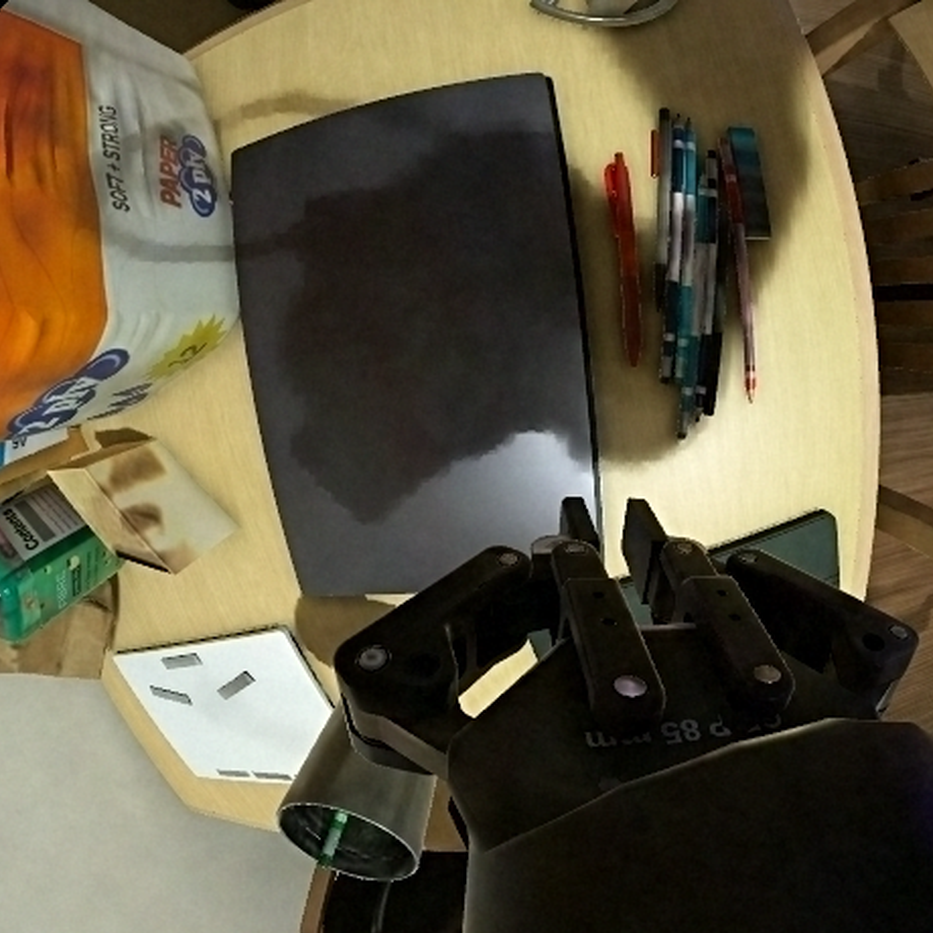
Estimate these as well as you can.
Q1. Operator question: is the dark grey laptop seen at [435, 250] to the gripper's left in this view?
A1. Yep

Q2. How far must the fingertips go to be at the red pen seen at [623, 213]? No need to be exact. Say it as you would aloud.
A2. Twenty centimetres

Q3. How deep is the dark grey laptop seen at [435, 250] relative to the fingertips, in the gripper's pointing direction? No need to be exact. Say it as you would aloud.
A3. Fourteen centimetres

Q4. How far should the end effector advance along its axis to be level with the white rectangular panel seen at [272, 706]? No need to be exact. Say it as you would aloud.
A4. Fourteen centimetres

Q5. State the lateral offset of the white rectangular panel seen at [272, 706] with respect to the gripper tips. No need to be exact. Say it as you would aloud.
A5. Left by twenty-seven centimetres

